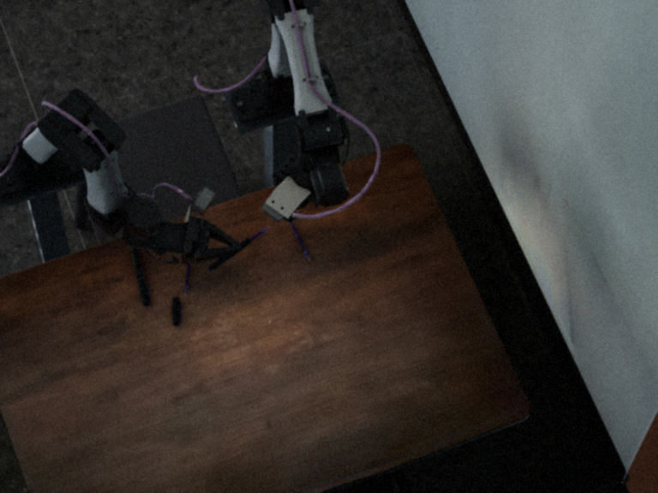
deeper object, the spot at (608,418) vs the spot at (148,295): the spot at (608,418)
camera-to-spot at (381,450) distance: 360cm
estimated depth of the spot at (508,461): 438cm
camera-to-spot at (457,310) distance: 372cm
